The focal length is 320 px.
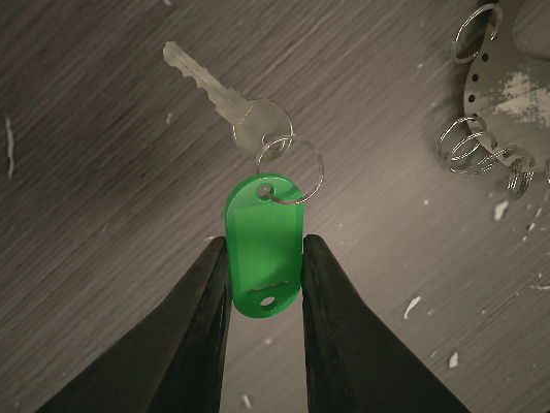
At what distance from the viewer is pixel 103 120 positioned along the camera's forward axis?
13.0 cm

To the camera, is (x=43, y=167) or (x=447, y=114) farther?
(x=447, y=114)

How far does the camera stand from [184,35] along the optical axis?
126 mm

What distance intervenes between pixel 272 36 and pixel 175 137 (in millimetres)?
59

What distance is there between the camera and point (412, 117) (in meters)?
0.156

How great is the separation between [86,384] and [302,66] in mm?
133

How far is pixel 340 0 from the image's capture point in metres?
0.134

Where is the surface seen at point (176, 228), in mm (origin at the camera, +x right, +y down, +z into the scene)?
(-46, 10, 149)

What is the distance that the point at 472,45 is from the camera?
15.1 centimetres

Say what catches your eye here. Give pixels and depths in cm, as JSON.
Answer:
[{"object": "green key tag", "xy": [265, 262], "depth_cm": 9.3}]

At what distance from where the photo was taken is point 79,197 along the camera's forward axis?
0.137 m

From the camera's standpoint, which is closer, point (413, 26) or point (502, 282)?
point (413, 26)

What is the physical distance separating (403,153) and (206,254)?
12.0cm

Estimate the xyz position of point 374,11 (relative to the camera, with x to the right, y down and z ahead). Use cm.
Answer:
(4.3, -8.4, 13.8)

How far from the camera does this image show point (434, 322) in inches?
7.86

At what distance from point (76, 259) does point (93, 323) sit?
34 mm

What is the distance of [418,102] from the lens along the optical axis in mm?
154
